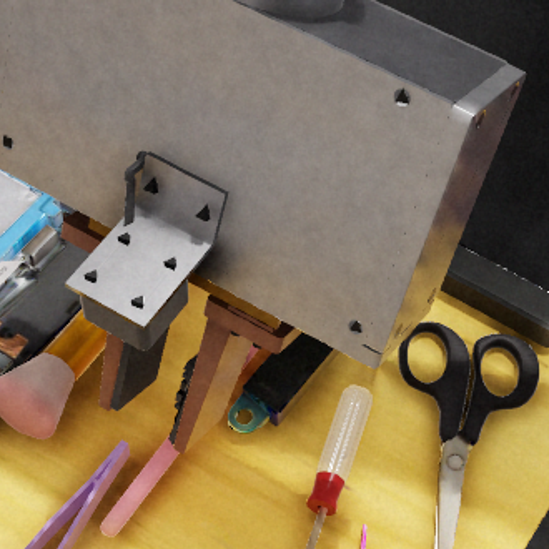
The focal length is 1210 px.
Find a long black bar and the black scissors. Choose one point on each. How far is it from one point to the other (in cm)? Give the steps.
Long black bar: at (481, 278), depth: about 48.4 cm
Black scissors: at (455, 395), depth: about 46.2 cm
Difference in the image plane: about 4.9 cm
Depth difference = 48.4 - 46.2 = 2.2 cm
Straight-line distance = sqrt(difference in the image plane^2 + depth difference^2) = sqrt(4.9^2 + 2.2^2) = 5.4 cm
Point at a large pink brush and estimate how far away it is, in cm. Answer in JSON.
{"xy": [45, 386], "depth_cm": 43.2}
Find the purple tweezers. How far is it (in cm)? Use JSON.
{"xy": [103, 481], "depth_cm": 43.2}
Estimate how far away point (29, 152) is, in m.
0.37
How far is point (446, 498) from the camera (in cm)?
44.0
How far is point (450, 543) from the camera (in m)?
0.43
